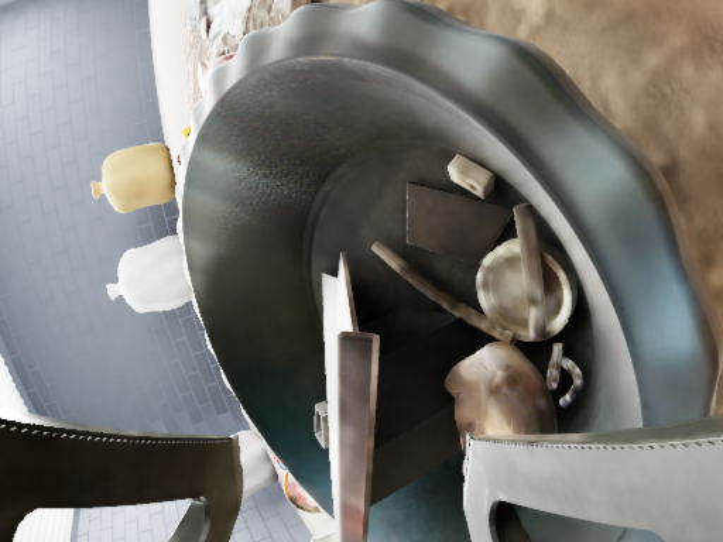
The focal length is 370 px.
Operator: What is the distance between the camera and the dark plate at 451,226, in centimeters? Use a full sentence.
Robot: The estimated depth of the dark plate at 451,226 from the camera is 17.8 cm.
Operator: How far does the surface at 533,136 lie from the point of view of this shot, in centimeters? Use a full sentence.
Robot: The distance from the camera to the surface at 533,136 is 6.6 cm.
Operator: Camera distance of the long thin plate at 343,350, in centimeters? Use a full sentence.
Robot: From the lens, the long thin plate at 343,350 is about 8.8 cm away.
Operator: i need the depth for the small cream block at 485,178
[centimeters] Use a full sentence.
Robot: From where the picture was taken, the small cream block at 485,178 is about 14.6 cm away.
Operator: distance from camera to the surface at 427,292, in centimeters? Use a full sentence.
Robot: Seen from the camera, the surface at 427,292 lies at a depth of 19.2 cm.
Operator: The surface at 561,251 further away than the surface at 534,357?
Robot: no
